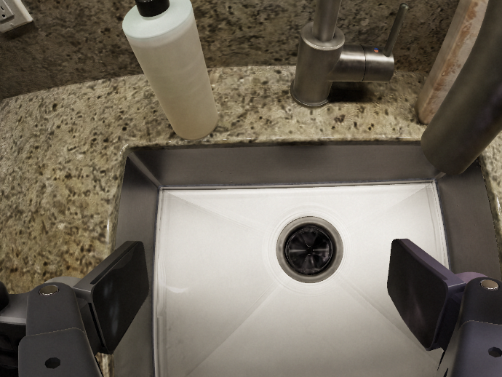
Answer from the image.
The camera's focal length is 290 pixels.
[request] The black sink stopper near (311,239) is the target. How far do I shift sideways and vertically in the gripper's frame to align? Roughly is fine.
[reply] Shift 3 inches to the right and 5 inches down.
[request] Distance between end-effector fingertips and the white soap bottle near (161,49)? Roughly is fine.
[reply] Something like 7 inches.
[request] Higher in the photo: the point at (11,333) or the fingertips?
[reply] In the photo, the fingertips appear higher than the point at (11,333).
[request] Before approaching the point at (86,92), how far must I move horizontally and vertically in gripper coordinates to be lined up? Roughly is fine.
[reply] Aligning the claw with the point at (86,92) in the gripper's frame takes 11 inches to the left and 5 inches up.
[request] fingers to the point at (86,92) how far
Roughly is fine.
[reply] I estimate 17 inches.
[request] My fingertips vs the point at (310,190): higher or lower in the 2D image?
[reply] In the 2D image, the fingertips appear lower than the point at (310,190).
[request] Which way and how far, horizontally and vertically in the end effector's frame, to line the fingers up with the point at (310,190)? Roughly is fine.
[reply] In the gripper's own frame, pointing the fingers straight at the point at (310,190) calls for a shift of 3 inches to the right and 2 inches down.
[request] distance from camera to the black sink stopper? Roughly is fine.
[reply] It's about 19 inches away.
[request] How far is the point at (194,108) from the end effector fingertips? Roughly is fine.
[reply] It's 9 inches.
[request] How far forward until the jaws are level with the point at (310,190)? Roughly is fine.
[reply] 15 inches or so.
